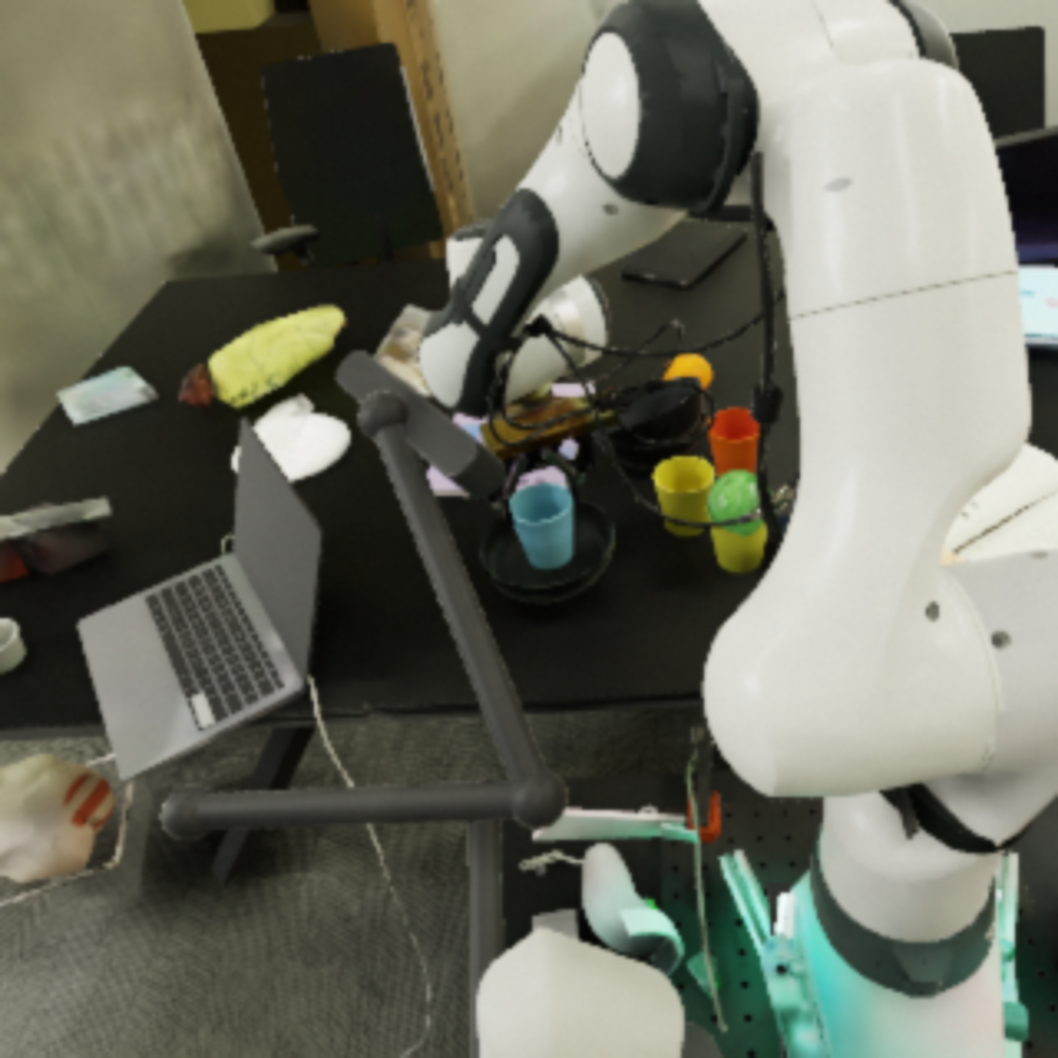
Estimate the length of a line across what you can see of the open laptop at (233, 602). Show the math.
Physical size ≈ 34.5 cm
Edges: (112, 755), (309, 509)
Apparent size = √((309 - 112)² + (755 - 509)²) = 315 px
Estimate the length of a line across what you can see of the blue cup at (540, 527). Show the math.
Physical size ≈ 10.5 cm
Edges: (540, 482), (540, 567)
Apparent size = 567 - 482 = 85 px
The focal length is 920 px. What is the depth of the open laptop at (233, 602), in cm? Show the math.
Distance from the camera = focal length · physical size / apparent size = 920 · 34.5 / 315 = 100.8 cm
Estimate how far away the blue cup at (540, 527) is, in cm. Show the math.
Distance from the camera = focal length · physical size / apparent size = 920 · 10.5 / 85 = 113.6 cm
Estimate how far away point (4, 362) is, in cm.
220.7
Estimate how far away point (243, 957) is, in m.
1.582
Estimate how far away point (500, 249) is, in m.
0.685
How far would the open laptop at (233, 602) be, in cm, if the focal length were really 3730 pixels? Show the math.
Distance from the camera = focal length · physical size / apparent size = 3730 · 34.5 / 315 = 408.5 cm
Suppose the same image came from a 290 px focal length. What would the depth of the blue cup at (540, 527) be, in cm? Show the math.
Distance from the camera = focal length · physical size / apparent size = 290 · 10.5 / 85 = 35.8 cm
